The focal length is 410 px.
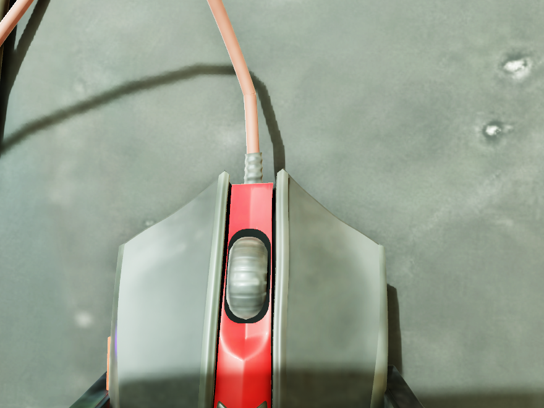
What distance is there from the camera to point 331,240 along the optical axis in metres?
0.102

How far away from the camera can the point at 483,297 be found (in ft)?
0.435

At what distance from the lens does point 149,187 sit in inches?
5.31

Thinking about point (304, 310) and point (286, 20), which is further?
point (286, 20)

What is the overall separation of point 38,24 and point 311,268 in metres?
0.120

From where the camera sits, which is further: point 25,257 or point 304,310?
point 25,257

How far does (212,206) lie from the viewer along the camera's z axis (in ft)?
0.339

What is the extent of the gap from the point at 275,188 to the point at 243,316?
0.115ft

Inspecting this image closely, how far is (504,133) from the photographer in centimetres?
13.1

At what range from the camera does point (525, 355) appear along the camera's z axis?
133mm

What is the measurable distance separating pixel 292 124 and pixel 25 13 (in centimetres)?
9.5

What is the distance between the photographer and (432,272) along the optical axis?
133mm

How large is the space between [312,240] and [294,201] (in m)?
0.011

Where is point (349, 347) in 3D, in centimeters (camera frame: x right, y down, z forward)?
(1.7, 3.2, 9.1)

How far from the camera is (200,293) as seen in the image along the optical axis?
93 millimetres

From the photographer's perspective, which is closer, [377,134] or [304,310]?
[304,310]

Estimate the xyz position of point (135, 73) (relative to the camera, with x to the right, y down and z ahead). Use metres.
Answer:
(-0.045, -0.043, 0.134)
